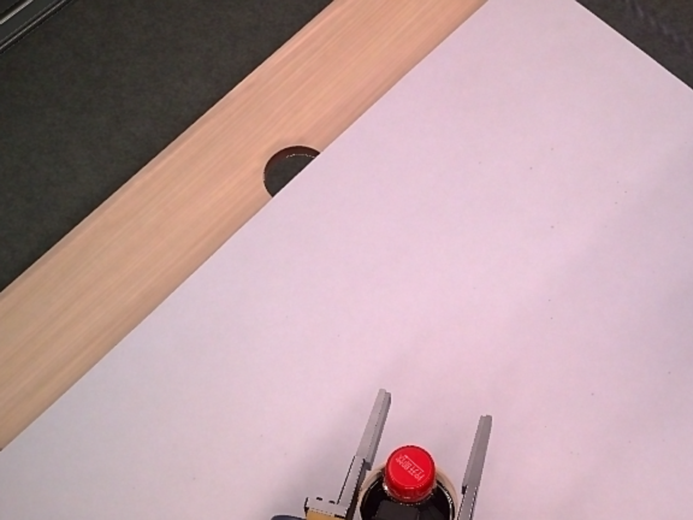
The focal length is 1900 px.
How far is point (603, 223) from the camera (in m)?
1.400
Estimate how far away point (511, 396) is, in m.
1.338
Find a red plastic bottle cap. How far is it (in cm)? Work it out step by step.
Pixel: (416, 478)
Endpoints: (410, 445), (410, 497)
Size in the image = 497 - 445 = 52 px
Physical size: about 3.1 cm
Depth = focal length * physical size / size in the image = 1900 * 3.1 / 52 = 113.3 cm
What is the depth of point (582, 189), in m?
1.412
